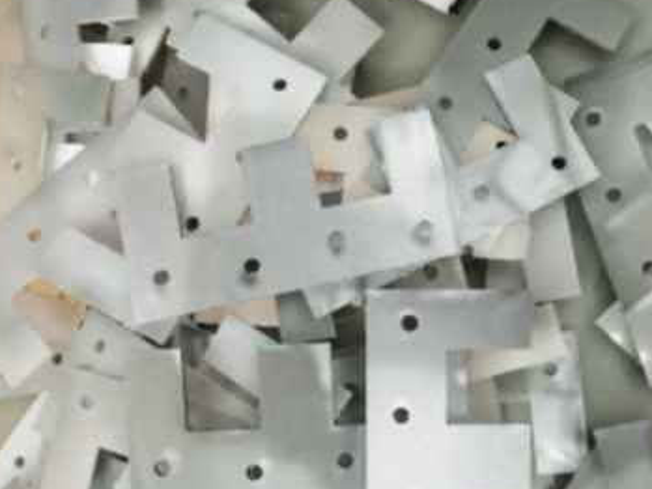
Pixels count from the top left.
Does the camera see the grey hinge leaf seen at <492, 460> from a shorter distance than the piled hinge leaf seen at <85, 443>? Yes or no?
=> Yes.
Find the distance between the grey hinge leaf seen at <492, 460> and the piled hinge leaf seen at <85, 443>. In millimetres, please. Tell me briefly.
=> Straight line: 138 millimeters.
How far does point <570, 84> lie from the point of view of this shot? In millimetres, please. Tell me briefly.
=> 145 millimeters or so.
